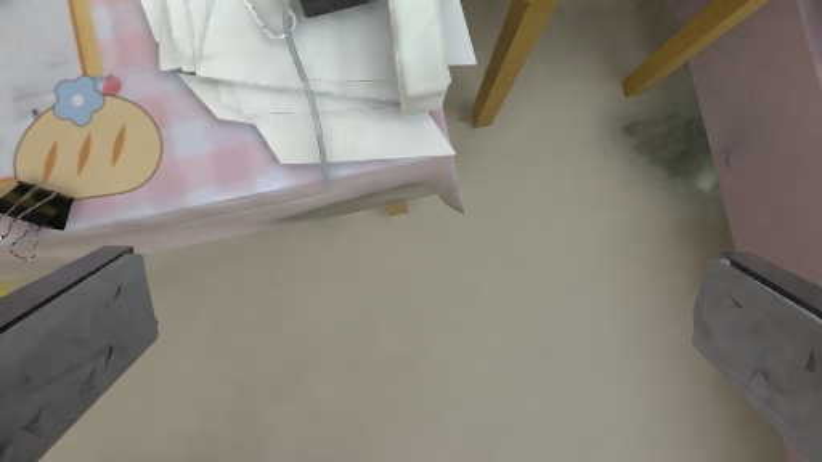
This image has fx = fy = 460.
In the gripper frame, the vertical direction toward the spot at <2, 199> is down.
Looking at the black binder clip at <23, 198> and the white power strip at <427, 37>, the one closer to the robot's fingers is the white power strip.
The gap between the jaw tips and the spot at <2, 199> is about 38.3 centimetres.
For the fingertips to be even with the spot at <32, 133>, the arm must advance 27.7 centimetres.
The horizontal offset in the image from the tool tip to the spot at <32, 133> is 28.7 centimetres to the left.
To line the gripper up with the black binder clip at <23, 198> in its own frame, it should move 27.9 centimetres to the left and 5.0 centimetres down.
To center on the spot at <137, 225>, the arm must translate left.
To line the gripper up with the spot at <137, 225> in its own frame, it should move 22.2 centimetres to the left and 8.0 centimetres down.
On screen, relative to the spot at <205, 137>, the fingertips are lower.
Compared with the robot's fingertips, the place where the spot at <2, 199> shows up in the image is higher.
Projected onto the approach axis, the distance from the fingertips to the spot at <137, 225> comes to 27.5 centimetres.
